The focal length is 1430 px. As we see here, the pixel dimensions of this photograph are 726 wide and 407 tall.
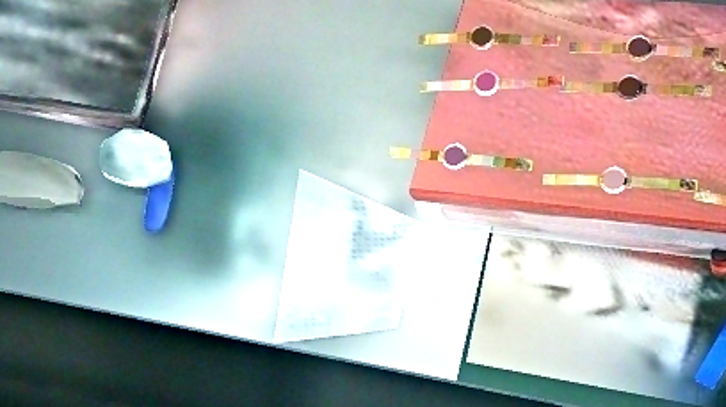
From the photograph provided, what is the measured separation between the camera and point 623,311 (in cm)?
214.2

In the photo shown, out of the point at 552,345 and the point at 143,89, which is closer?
the point at 552,345

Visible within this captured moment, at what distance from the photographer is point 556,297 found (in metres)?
2.174

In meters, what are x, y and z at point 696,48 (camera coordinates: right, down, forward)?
(0.486, -0.225, 2.089)

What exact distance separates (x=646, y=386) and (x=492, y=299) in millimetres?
270

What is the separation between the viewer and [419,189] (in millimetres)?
2141

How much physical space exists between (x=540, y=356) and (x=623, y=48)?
476mm

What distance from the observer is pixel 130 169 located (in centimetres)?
234.0

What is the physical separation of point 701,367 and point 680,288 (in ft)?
0.408

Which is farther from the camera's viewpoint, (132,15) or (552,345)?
(132,15)

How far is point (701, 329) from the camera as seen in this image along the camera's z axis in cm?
210.7

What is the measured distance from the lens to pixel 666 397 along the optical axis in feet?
6.862

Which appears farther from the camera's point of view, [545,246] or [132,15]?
[132,15]

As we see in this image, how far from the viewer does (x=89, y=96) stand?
2369mm

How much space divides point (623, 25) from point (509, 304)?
45.4 centimetres

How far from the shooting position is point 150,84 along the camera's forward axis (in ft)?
7.887

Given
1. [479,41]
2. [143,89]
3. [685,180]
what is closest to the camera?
[685,180]

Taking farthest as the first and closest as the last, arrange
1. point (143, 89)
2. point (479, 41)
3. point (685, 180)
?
1. point (143, 89)
2. point (479, 41)
3. point (685, 180)

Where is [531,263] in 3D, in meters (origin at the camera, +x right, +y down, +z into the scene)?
(0.259, 0.093, 2.198)

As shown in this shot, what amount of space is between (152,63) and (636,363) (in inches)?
36.58

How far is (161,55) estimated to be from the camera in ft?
8.024

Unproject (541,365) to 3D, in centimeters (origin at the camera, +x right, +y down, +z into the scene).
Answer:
(27.0, 24.5, 215.0)

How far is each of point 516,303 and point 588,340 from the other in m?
0.123
